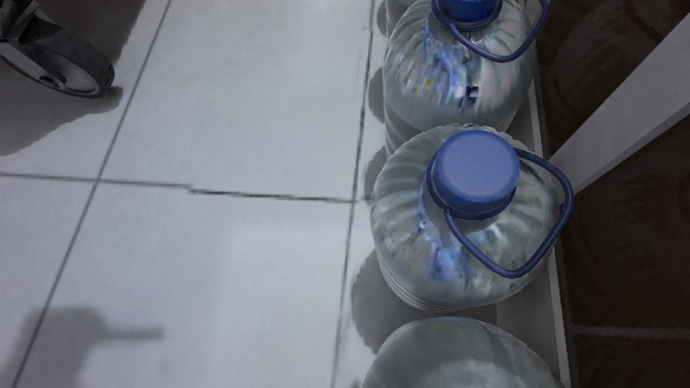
How far back from the lens is point (399, 374), in centimeters? Leave out the unit.
21.4

What depth would a depth sensor at the camera report for point (421, 238), in centimeters? Leave out the unit.
23.4

What's the camera depth reading for point (187, 347), in centimeters? Leave out the unit.
49.6

What is the distance between the camera and point (279, 143), in centimeters? Leave out the unit.
59.5

